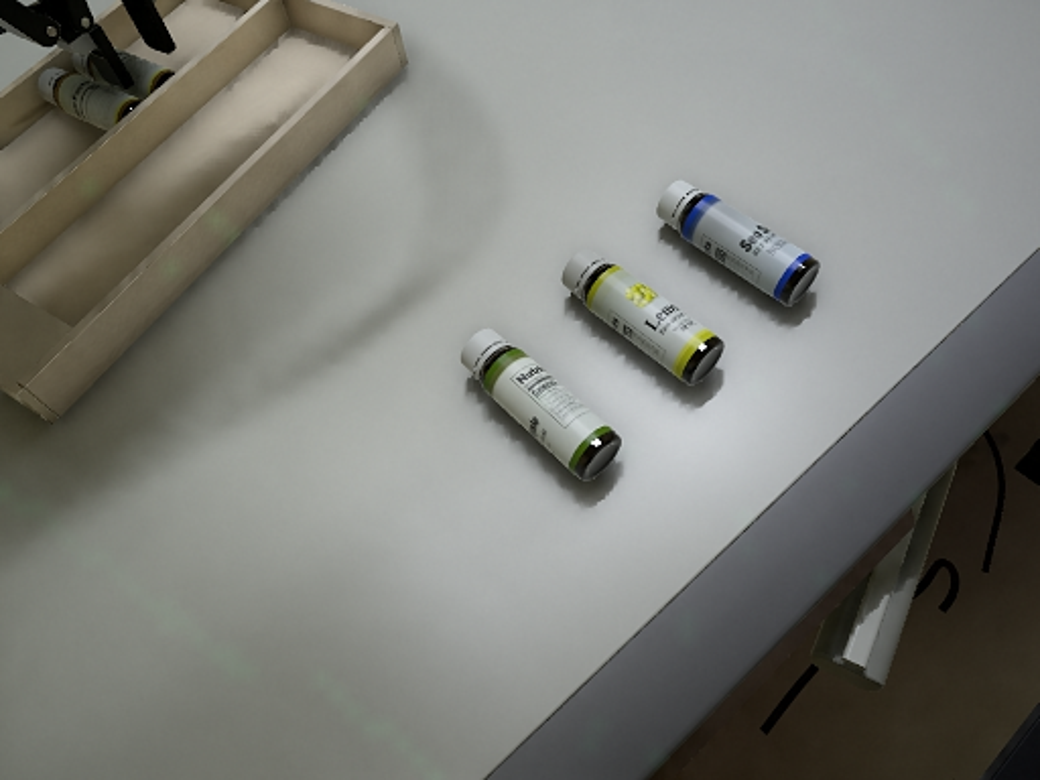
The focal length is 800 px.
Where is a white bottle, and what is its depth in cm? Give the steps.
Pixel: (659, 315)
Opposite edges: (591, 277), (712, 368)
Span in the image = √((712 - 591)² + (368 - 277)²) = 151 px
True span ≈ 6.6 cm
Distance from the camera = focal length × true span / span in the image = 800 × 6.6 / 151 = 35.0 cm
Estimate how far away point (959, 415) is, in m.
0.338
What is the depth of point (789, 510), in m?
0.316
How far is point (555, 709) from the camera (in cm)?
28.5
